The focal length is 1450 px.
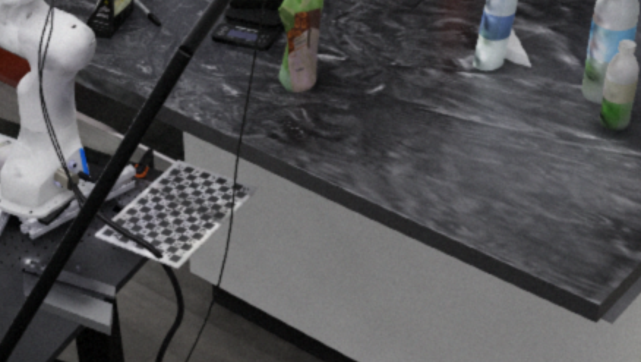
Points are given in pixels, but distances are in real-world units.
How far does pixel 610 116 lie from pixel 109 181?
101.1 centimetres

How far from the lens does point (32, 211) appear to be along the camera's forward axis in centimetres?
283.1

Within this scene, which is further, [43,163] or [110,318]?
[43,163]

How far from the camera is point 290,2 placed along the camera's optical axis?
278.8 centimetres

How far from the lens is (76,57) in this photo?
268.3 centimetres

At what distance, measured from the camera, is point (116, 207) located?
2956mm

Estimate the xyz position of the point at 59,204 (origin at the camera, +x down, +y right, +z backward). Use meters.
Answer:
(0.045, -0.516, -2.851)

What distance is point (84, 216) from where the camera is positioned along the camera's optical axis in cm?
227.4

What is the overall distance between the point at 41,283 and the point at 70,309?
34.7 centimetres

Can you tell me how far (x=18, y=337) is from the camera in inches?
92.23

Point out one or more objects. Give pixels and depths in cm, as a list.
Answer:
- small bottle (613, 82): 272.8 cm
- green brown snack bag (299, 76): 286.0 cm

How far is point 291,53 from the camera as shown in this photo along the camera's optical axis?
9.243 feet

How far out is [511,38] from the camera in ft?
9.844

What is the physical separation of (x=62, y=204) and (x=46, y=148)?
0.116 meters

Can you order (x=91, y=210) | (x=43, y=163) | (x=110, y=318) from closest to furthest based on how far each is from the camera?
(x=91, y=210), (x=110, y=318), (x=43, y=163)

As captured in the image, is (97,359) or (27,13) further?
(97,359)

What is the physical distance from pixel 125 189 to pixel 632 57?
3.365 ft

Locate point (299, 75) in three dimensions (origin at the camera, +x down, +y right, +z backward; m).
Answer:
(-0.205, -0.042, -2.857)
